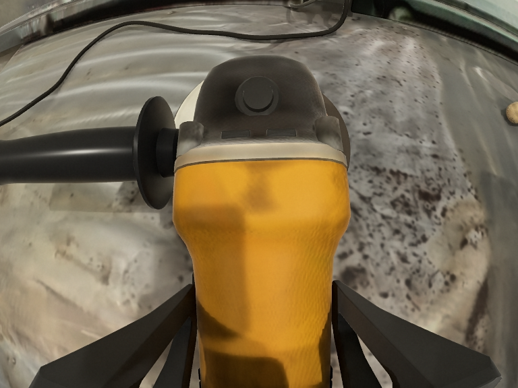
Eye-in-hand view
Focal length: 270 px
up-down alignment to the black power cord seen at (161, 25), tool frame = up: 19.3 centimetres
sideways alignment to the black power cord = left: 14.8 centimetres
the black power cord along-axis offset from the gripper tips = 31.0 centimetres
